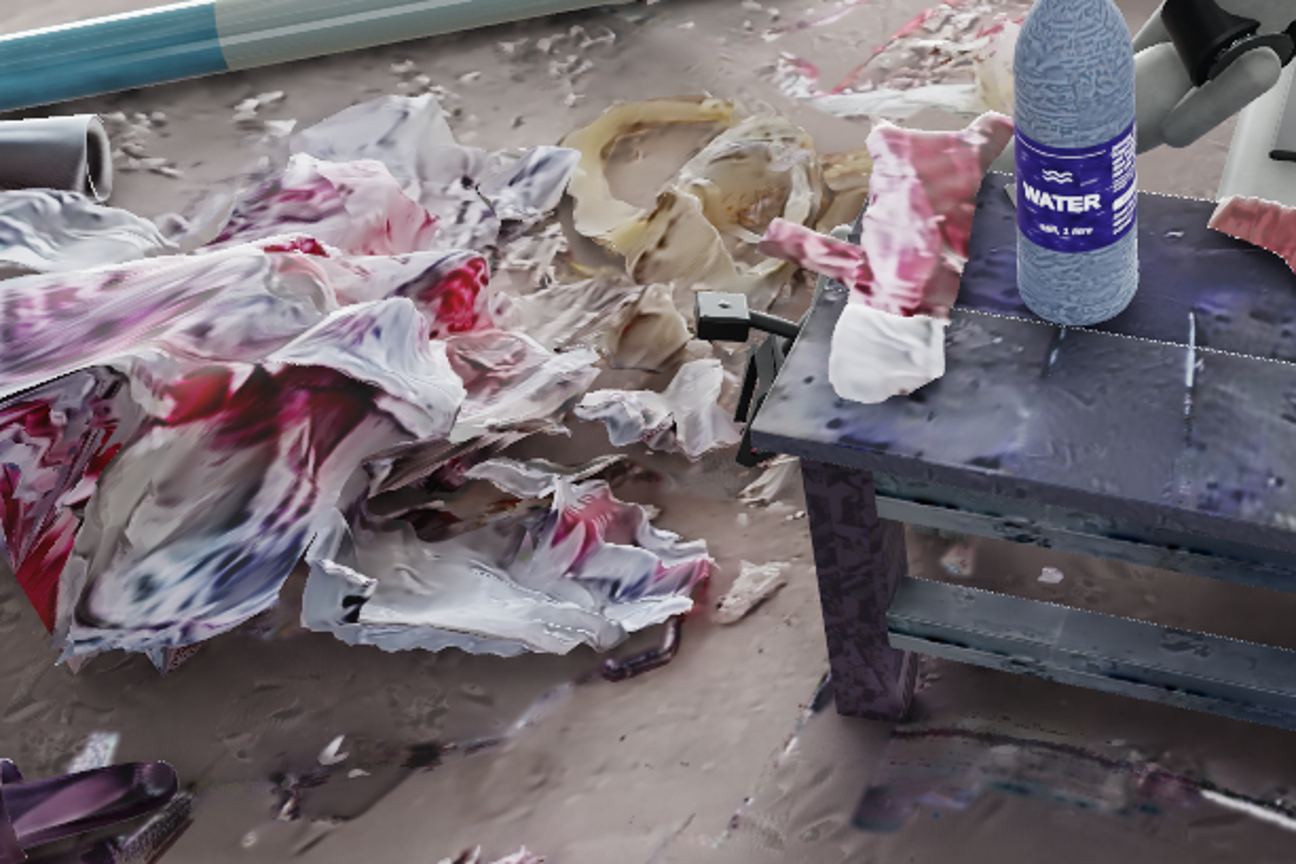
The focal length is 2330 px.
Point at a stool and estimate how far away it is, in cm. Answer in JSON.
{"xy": [1155, 438], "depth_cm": 146.2}
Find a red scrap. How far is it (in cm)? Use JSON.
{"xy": [929, 222], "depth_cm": 161.8}
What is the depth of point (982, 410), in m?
1.50
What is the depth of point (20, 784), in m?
1.80
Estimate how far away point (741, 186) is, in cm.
218.2
